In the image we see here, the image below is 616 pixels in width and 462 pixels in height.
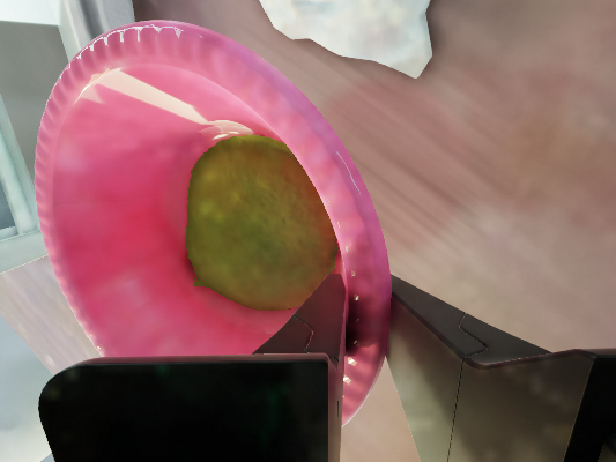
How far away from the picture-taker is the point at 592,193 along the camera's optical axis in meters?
0.149

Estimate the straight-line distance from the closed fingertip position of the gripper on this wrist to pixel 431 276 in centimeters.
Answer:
10.0

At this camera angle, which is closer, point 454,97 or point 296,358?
point 296,358

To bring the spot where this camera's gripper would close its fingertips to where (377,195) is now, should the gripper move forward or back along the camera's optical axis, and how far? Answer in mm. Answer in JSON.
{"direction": "forward", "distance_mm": 85}

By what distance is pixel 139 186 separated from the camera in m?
0.159

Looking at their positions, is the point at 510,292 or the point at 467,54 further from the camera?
the point at 510,292

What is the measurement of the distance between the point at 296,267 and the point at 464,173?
0.310ft

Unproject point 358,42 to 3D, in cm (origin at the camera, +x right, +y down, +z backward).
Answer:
(2.5, -9.1, -17.0)

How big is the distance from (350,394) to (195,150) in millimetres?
116

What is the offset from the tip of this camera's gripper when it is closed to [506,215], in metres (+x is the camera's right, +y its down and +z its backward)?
(0.080, -0.025, -0.058)

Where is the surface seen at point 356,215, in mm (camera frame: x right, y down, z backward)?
(11, -4, -81)

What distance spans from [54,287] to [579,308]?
0.475m

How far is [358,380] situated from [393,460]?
0.639ft

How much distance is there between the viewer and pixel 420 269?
0.639ft

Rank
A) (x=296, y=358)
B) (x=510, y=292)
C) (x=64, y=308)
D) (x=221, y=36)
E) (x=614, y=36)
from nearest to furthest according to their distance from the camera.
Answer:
(x=296, y=358), (x=221, y=36), (x=614, y=36), (x=510, y=292), (x=64, y=308)

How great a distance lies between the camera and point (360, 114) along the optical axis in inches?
7.30

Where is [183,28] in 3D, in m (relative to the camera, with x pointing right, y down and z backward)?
(-0.031, -0.050, -0.088)

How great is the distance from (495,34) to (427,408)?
0.500ft

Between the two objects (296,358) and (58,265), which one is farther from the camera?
(58,265)

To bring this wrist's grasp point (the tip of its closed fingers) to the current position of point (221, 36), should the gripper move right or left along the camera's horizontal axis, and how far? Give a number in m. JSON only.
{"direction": "left", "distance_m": 0.035}

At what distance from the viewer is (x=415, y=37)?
15.8 centimetres

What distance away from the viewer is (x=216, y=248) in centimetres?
16.1

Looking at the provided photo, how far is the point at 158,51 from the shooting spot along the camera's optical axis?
0.092 metres

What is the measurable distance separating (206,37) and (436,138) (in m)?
0.122

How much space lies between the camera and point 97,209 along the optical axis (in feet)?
0.499

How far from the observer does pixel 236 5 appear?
0.200 meters

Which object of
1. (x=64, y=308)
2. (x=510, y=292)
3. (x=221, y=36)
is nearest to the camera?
(x=221, y=36)
